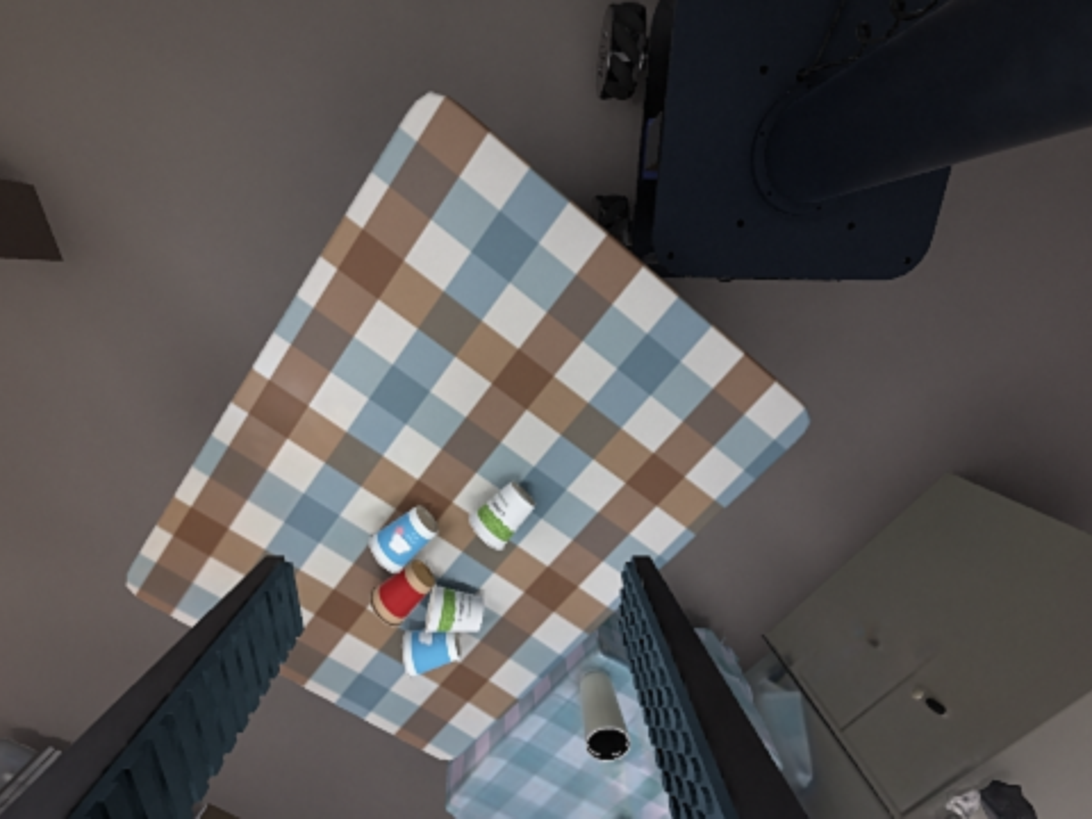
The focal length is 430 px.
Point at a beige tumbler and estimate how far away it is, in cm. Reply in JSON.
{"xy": [610, 745], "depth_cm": 79.0}
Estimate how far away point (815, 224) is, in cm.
72.6
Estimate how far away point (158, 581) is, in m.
0.712
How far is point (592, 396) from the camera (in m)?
0.629
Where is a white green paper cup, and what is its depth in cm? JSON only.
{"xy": [510, 501], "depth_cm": 62.0}
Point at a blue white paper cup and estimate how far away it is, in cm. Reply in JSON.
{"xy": [399, 535], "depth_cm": 62.9}
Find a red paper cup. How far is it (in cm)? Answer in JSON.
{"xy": [383, 599], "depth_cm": 65.8}
